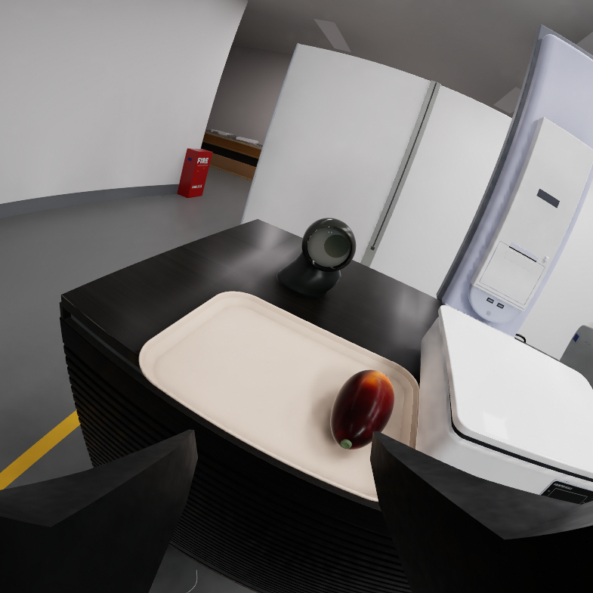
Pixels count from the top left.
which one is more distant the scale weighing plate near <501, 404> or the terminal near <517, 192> My answer is the terminal.
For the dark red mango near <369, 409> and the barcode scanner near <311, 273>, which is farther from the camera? Looks like the barcode scanner.
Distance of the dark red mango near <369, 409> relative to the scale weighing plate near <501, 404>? That's roughly 16.1 cm.
